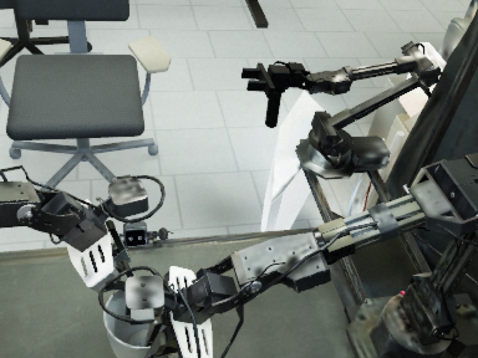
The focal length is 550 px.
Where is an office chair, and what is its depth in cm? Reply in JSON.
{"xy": [95, 85], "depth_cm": 203.9}
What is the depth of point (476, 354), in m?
1.019
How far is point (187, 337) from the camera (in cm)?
74.3
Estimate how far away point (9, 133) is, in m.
1.824
